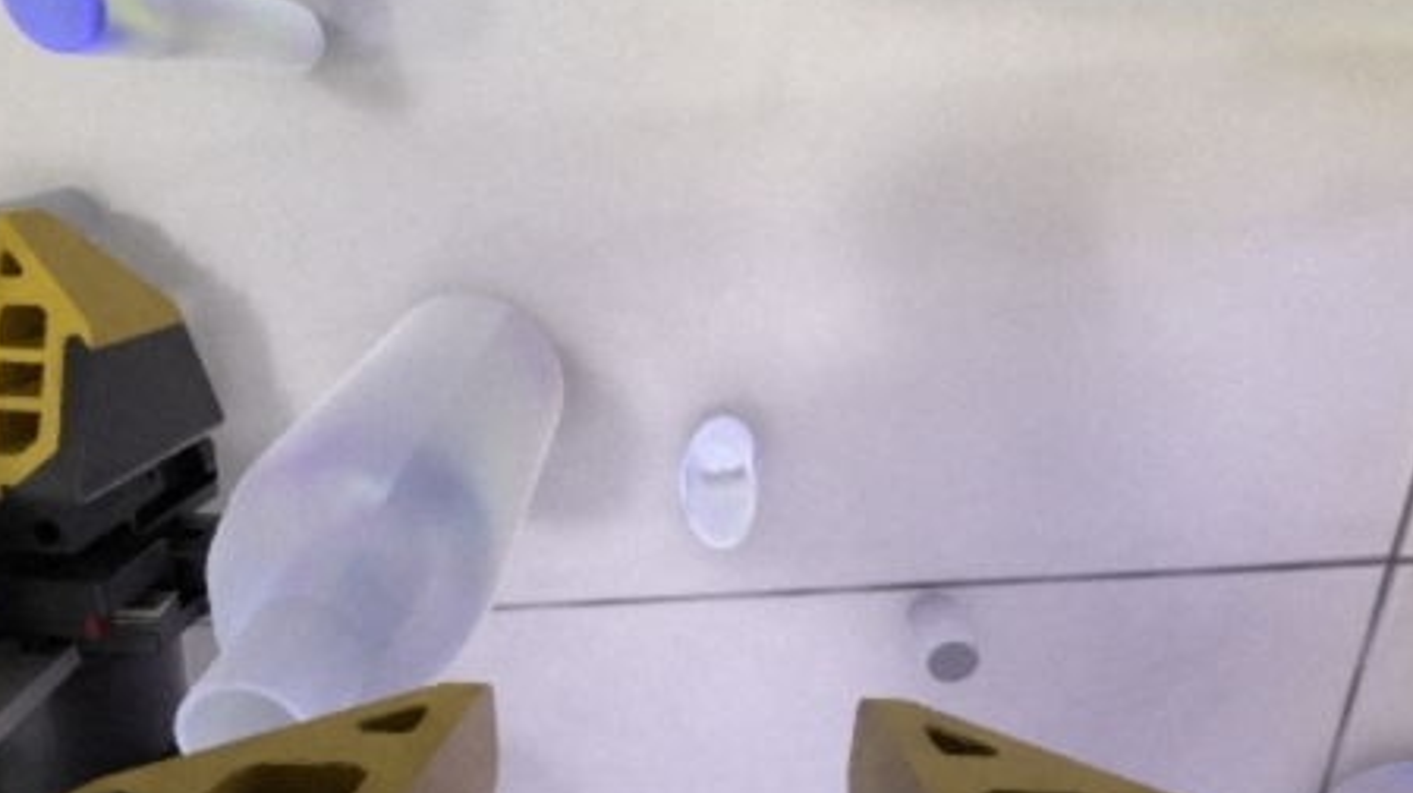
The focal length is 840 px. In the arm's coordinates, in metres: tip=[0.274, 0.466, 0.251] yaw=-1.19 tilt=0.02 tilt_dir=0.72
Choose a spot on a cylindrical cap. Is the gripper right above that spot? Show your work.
Cylindrical cap: at (948, 637)
Where the gripper would land: (689, 324)
Offset right in the image ≈ 0.079 m
Offset up in the image ≈ -0.085 m
Image right, in the arm's axes = (cos(yaw), sin(yaw)) = (cos(-1.19), sin(-1.19)) = (0.372, -0.928)
Image up, in the arm's axes = (-sin(yaw), cos(yaw)) = (0.928, 0.372)
Move = offset right × image right + offset up × image up = 0.079 × (0.372, -0.928) + (-0.085) × (0.928, 0.372) = (-0.049, -0.105) m
New position = tip + move = (0.274, 0.466) + (-0.049, -0.105) = (0.225, 0.361) m
Length of the move = √((-0.049)² + (-0.105)²) = 0.116 m
Lined up (within 0.02 m)? 0.116 ≥ 0.02, so no
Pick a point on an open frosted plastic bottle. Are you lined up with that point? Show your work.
Open frosted plastic bottle: at (297, 580)
Where the gripper would land: (689, 324)
Offset right in the image ≈ -0.059 m
Offset up in the image ≈ -0.008 m
Image right, in the arm's axes = (cos(yaw), sin(yaw)) = (cos(-1.19), sin(-1.19)) = (0.372, -0.928)
Image up, in the arm's axes = (-sin(yaw), cos(yaw)) = (0.928, 0.372)
Move = offset right × image right + offset up × image up = -0.059 × (0.372, -0.928) + (-0.008) × (0.928, 0.372) = (-0.029, 0.052) m
New position = tip + move = (0.274, 0.466) + (-0.029, 0.052) = (0.245, 0.518) m
Length of the move = √((-0.029)² + 0.052²) = 0.060 m
Lined up (within 0.02 m)? 0.060 ≥ 0.02, so no
